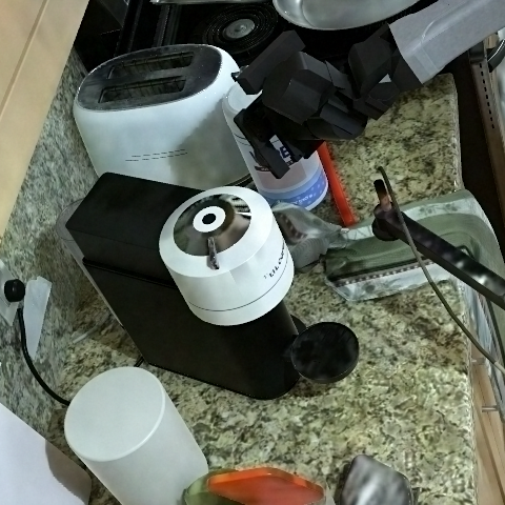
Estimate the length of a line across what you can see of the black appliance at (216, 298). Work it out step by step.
True size ≈ 35.0 cm
Edge pixels: (136, 177), (281, 396)
Size in the image = sqrt((281 - 136)^2 + (396 - 177)^2) = 263 px
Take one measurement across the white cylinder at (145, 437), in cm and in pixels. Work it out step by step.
True size ≈ 12.6 cm
Edge pixels: (91, 470), (180, 416)
Size in the image = sqrt((180 - 91)^2 + (470 - 416)^2) = 104 px
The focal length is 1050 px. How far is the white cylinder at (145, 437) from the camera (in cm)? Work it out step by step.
Depth = focal length * true size / size in the image = 1050 * 12.6 / 104 = 127.2 cm
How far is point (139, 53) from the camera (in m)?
1.711
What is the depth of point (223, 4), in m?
1.971
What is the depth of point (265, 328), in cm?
132.5
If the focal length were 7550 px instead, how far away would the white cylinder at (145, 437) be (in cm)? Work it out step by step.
Depth = focal length * true size / size in the image = 7550 * 12.6 / 104 = 914.7 cm
